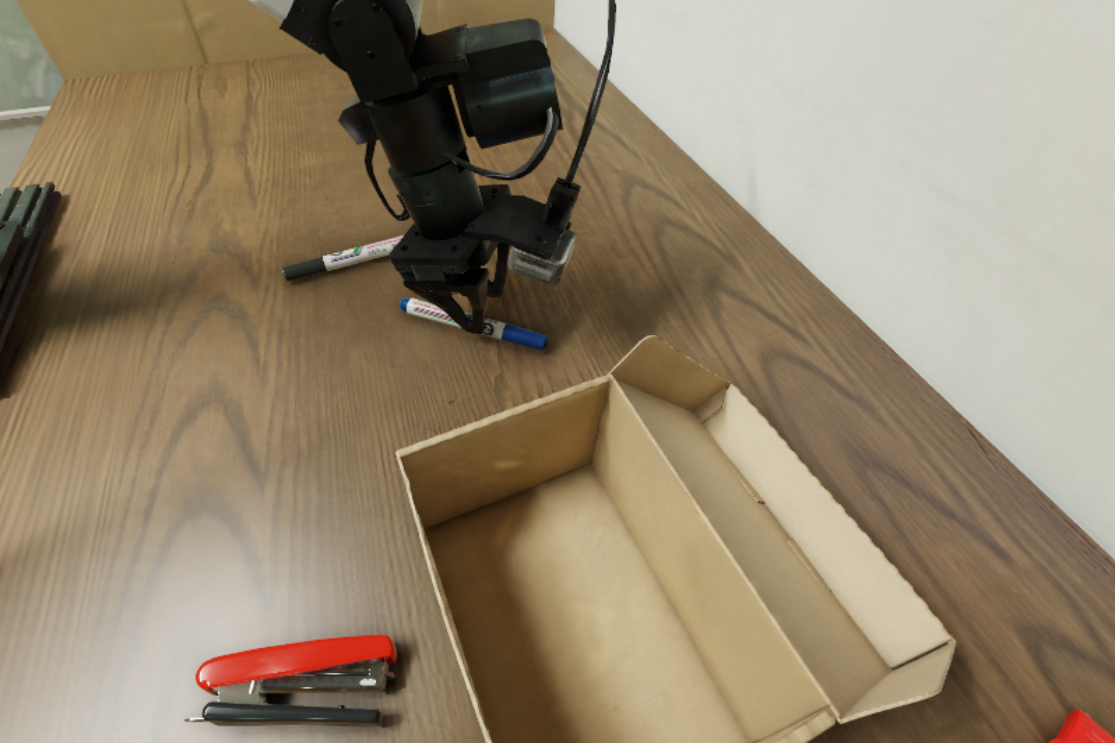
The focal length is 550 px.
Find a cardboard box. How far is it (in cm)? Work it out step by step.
Position in the image: (632, 581)
Edges: (466, 685), (821, 485)
Size in the image = sqrt((821 - 466)**2 + (685 - 485)**2) = 407 px
True size ~ 25.9 cm
Distance = focal length * true size / size in the image = 550 * 25.9 / 407 = 35.0 cm
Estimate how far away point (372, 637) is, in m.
0.314
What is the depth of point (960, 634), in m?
0.340
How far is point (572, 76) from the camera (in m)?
0.900
